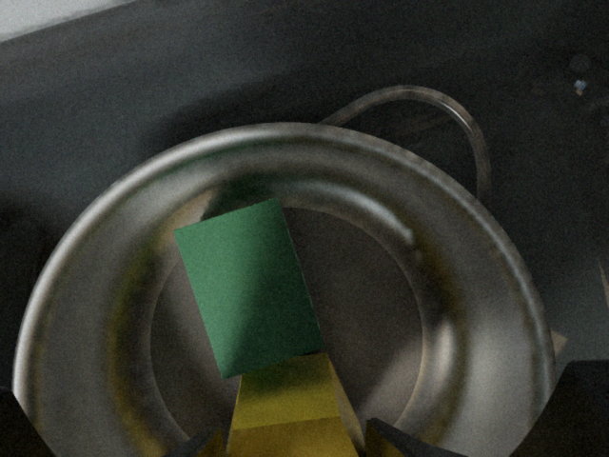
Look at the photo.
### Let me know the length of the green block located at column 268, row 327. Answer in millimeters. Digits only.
38

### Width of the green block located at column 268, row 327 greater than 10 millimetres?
yes

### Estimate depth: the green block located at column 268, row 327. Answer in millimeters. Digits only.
144

